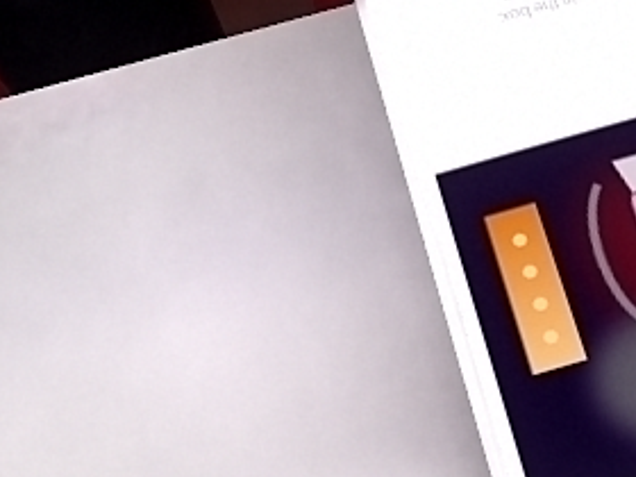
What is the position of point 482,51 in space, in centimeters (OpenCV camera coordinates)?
(3.7, -4.3, 18.9)

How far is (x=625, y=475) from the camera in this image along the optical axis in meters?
0.17

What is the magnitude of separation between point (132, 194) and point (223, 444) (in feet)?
0.30

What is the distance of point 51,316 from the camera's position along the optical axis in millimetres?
282

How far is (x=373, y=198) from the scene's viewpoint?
0.913 ft

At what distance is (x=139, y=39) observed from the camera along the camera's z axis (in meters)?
0.45

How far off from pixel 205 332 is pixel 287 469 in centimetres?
4.9

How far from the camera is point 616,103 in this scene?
0.597 feet

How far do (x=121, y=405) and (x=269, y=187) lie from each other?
0.265 ft

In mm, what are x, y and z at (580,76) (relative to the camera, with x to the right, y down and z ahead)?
(59, -36, 184)

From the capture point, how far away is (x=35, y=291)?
287 millimetres

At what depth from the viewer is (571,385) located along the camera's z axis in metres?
0.17

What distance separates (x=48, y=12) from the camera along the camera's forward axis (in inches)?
16.36

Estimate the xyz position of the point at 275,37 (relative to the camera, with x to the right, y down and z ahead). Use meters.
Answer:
(-0.015, -0.075, 0.316)

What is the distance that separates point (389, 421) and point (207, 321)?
0.07 m

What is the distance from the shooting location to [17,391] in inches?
10.73
